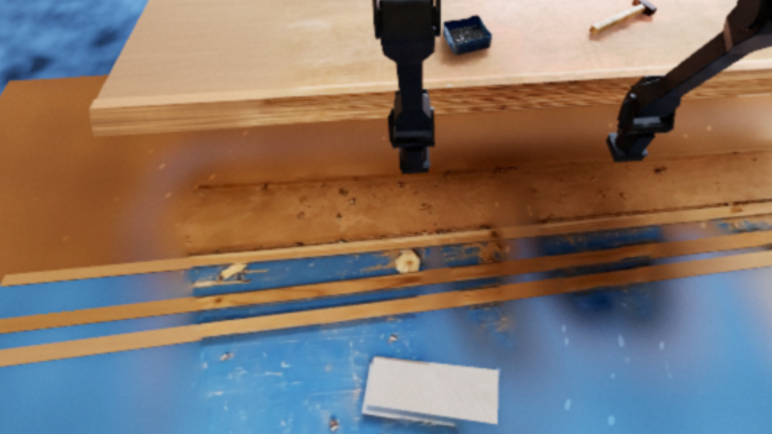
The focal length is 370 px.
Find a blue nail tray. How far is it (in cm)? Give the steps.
Location: (461, 50)
Opposite edges: (445, 39), (488, 29)
Span in pixels = √((488 - 445)² + (39 - 29)²) = 44 px
Physical span ≈ 11.9 cm
Depth = focal length × physical span / span in pixels = 370 × 11.9 / 44 = 100.1 cm
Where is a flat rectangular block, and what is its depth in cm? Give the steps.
Location: (467, 387)
Opposite edges: (370, 381), (497, 397)
Span in pixels = √((497 - 370)² + (397 - 381)²) = 128 px
Physical span ≈ 29.4 cm
Depth = focal length × physical span / span in pixels = 370 × 29.4 / 128 = 85.0 cm
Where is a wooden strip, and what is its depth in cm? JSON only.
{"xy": [114, 342], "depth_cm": 95.5}
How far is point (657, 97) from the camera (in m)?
0.670
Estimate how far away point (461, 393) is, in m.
0.862
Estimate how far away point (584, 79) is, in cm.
93.1
